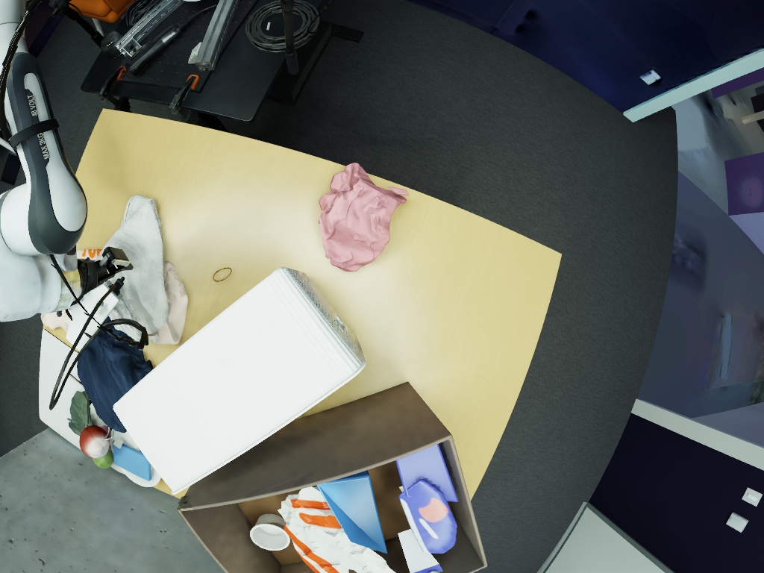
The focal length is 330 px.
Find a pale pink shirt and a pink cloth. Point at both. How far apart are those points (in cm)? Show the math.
Pale pink shirt: at (175, 328), depth: about 61.2 cm
Pink cloth: at (362, 230), depth: about 56.5 cm
Offset in the image plane: about 44.9 cm
Depth offset = 61.2 - 56.5 = 4.7 cm
Distance = sqrt(offset in the image plane^2 + depth offset^2) = sqrt(44.9^2 + 4.7^2) = 45.1 cm
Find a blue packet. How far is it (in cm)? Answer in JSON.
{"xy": [424, 500], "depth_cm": 45.2}
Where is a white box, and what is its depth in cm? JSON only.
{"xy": [235, 354], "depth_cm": 38.0}
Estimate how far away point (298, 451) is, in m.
0.52
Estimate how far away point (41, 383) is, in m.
0.55
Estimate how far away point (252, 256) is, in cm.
64.2
